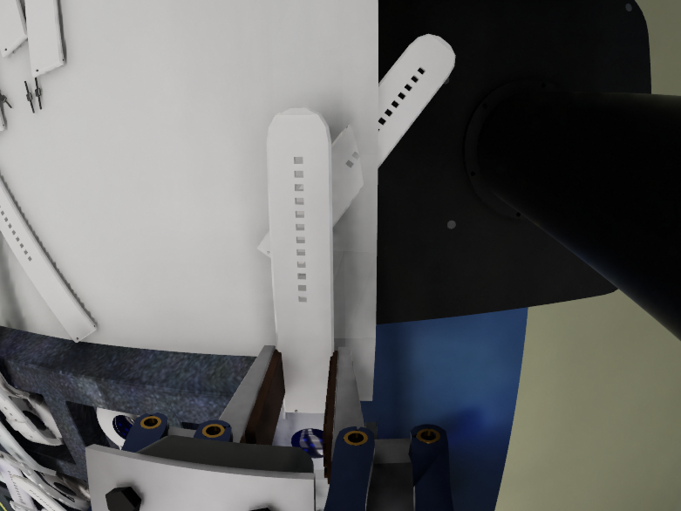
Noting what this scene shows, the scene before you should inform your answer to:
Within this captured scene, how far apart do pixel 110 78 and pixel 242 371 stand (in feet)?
0.506

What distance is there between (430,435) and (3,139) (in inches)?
9.69

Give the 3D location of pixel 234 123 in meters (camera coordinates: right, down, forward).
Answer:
(-0.046, -0.056, 0.171)

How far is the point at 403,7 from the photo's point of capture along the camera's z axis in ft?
1.506

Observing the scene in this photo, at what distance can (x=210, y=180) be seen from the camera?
0.590 feet

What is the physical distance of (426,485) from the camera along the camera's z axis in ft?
0.269

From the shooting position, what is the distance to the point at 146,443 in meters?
0.093

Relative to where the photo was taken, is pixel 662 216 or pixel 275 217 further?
pixel 662 216

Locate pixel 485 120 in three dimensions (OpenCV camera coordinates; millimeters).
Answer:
(184, -170, 494)

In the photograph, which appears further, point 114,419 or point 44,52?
point 114,419

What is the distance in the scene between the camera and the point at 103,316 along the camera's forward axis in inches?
8.20

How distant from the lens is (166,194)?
0.599 ft

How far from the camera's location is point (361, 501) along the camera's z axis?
7.8cm

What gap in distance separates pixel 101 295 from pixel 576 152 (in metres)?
0.326

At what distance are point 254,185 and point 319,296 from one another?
0.063m

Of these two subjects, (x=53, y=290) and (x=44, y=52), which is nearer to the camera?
(x=44, y=52)

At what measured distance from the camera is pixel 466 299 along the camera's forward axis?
60.1 centimetres
